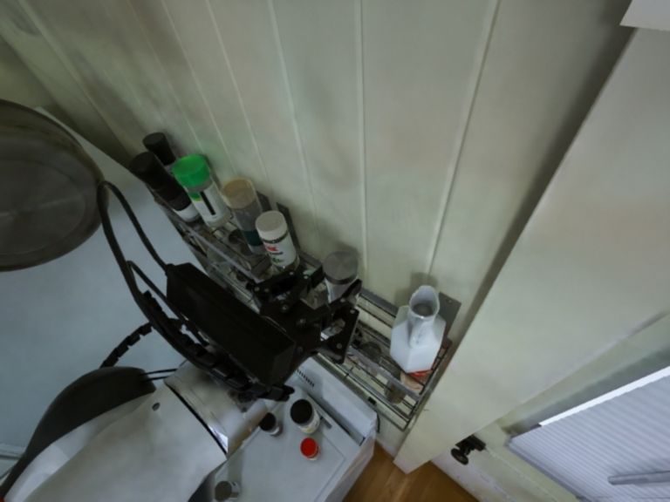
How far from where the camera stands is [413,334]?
0.298 meters

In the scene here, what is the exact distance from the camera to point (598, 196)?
0.160 m

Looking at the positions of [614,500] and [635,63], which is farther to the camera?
[614,500]

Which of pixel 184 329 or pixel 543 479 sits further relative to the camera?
pixel 184 329

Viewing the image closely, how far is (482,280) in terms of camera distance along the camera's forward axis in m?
0.291

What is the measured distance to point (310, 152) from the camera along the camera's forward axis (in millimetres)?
332

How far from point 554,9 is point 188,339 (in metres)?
0.310

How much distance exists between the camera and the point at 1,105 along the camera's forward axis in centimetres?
42.4

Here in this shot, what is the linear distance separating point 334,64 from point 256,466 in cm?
108.8

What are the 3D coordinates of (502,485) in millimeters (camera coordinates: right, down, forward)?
(615, 861, 1141)

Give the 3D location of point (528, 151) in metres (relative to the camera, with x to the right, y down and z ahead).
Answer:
(0.117, -0.060, 0.188)

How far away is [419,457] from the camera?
1052 mm

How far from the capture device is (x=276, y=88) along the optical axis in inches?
11.73

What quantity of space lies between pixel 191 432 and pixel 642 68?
0.330 meters

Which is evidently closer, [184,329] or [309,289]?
[309,289]

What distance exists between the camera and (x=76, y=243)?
20.82 inches

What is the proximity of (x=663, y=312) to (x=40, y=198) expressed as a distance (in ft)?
2.222
